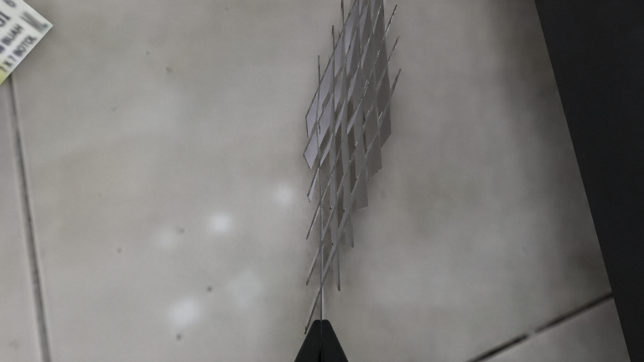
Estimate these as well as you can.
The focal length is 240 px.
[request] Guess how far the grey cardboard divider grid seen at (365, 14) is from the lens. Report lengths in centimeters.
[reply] Around 13.7 cm.
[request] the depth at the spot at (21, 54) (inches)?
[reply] Maybe 6.7 in.
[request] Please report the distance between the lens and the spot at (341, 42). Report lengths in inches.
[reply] It's 5.3 in away.
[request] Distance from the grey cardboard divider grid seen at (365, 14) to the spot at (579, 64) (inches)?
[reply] Roughly 4.3 in in a straight line.
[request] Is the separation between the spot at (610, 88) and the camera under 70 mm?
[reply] nope
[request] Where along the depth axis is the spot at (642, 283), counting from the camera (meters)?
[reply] The camera is 0.096 m from the spot at (642, 283).
